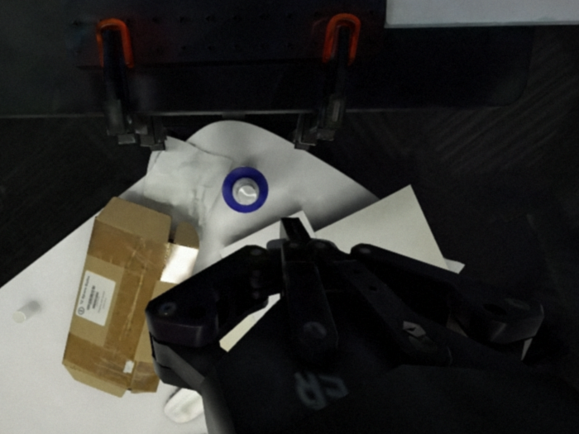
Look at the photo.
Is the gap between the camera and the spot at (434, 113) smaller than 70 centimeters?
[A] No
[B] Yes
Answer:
[A] No
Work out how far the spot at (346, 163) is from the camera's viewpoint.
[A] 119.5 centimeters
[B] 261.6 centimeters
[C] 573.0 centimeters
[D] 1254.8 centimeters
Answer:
[A] 119.5 centimeters
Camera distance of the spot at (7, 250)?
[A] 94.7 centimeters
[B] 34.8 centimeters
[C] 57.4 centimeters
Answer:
[A] 94.7 centimeters
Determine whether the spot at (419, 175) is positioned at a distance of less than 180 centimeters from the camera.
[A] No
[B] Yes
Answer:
[B] Yes
